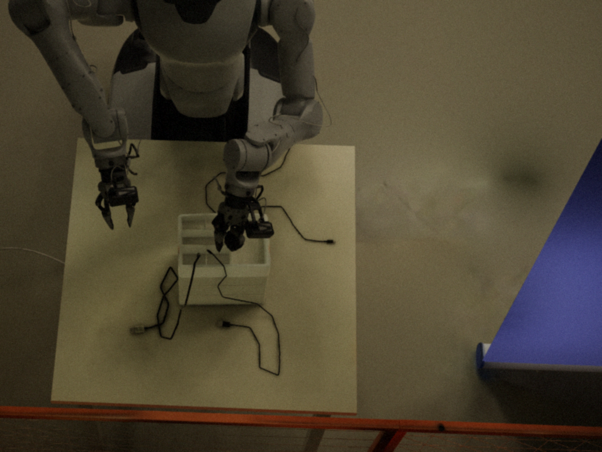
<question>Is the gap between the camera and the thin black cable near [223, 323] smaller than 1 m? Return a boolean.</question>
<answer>False</answer>
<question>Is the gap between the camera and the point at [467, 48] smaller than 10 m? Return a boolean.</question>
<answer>True</answer>
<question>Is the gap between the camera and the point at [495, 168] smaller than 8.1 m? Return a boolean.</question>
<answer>True</answer>
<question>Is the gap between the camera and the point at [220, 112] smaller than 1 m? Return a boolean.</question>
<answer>False</answer>
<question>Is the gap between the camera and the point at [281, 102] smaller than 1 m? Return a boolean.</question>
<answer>False</answer>
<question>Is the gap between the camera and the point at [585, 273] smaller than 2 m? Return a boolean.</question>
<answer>False</answer>
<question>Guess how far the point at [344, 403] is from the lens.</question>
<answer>Around 3.19 m.</answer>
